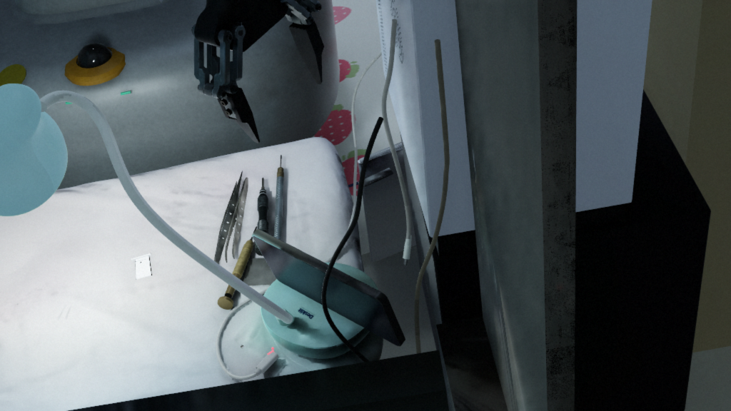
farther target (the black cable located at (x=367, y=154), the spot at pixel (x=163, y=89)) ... The spot at pixel (x=163, y=89)
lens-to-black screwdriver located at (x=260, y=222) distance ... 1092 mm
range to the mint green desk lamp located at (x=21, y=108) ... 767 mm
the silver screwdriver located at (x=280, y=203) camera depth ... 1120 mm
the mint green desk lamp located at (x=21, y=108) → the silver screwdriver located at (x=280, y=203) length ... 397 mm
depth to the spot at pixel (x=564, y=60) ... 501 mm
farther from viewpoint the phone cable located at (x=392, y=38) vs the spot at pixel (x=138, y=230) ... The spot at pixel (x=138, y=230)
